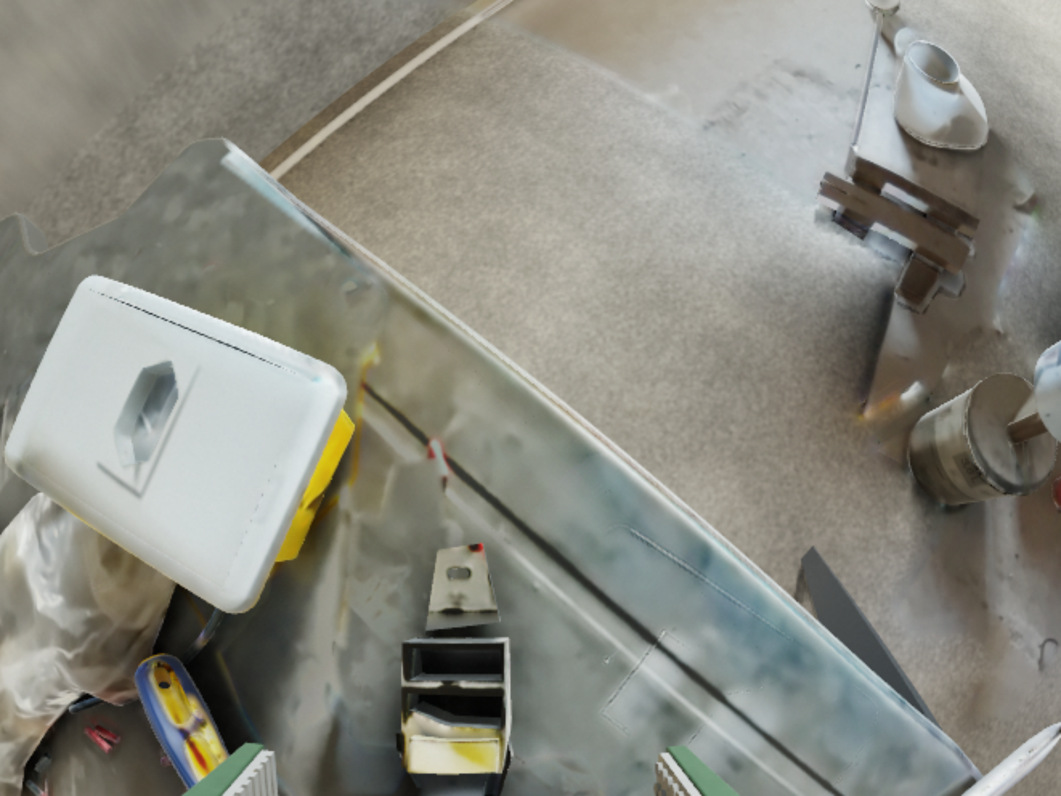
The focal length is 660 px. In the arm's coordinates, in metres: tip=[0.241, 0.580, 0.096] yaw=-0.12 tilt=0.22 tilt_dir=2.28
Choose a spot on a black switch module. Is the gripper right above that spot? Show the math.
Black switch module: at (464, 763)
Where the gripper would land: (485, 747)
Error right in the image ≈ -0.005 m
Error up in the image ≈ -0.005 m
Image right, in the arm's axes = (cos(yaw), sin(yaw)) = (cos(-0.12), sin(-0.12)) = (0.993, -0.120)
Image up, in the arm's axes = (-sin(yaw), cos(yaw)) = (0.120, 0.993)
Move = error right × image right + error up × image up = -0.005 × (0.993, -0.120) + (-0.005) × (0.120, 0.993) = (-0.006, -0.004) m
Target = tip + move = (0.241, 0.580) + (-0.006, -0.004) = (0.235, 0.576) m
Length of the move = √((-0.006)² + (-0.004)²) = 0.007 m
Lined up (within 0.02 m)? 0.007 < 0.02, so yes
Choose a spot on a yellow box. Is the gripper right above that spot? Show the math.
Yellow box: at (244, 485)
Where the gripper would land: (485, 747)
Error right in the image ≈ -0.062 m
Error up in the image ≈ 0.075 m
Image right, in the arm's axes = (cos(yaw), sin(yaw)) = (cos(-0.12), sin(-0.12)) = (0.993, -0.120)
Image up, in the arm's axes = (-sin(yaw), cos(yaw)) = (0.120, 0.993)
Move = error right × image right + error up × image up = -0.062 × (0.993, -0.120) + 0.075 × (0.120, 0.993) = (-0.053, 0.082) m
Target = tip + move = (0.241, 0.580) + (-0.053, 0.082) = (0.188, 0.662) m
Length of the move = √((-0.053)² + 0.082²) = 0.098 m
Lined up (within 0.02 m)? 0.098 ≥ 0.02, so no
